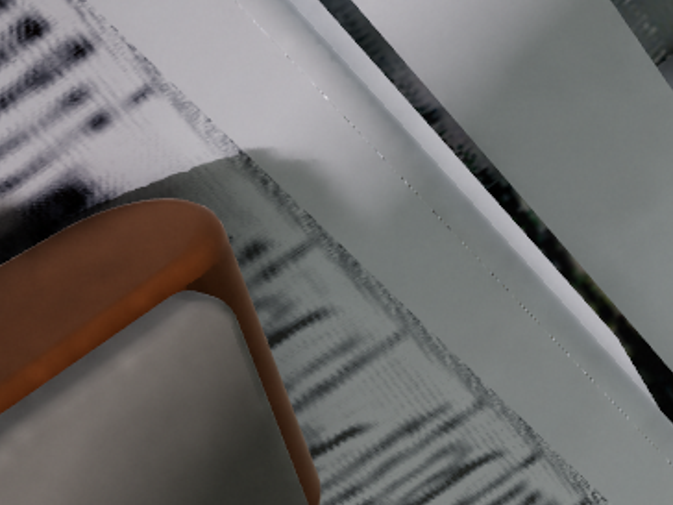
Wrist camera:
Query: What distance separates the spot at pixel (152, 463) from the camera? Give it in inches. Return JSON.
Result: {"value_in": 6.0}
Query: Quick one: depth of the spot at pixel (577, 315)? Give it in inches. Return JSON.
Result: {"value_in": 8.4}
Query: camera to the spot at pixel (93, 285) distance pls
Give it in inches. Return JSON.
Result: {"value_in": 6.2}
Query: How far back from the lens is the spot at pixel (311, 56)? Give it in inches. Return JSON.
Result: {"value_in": 6.6}
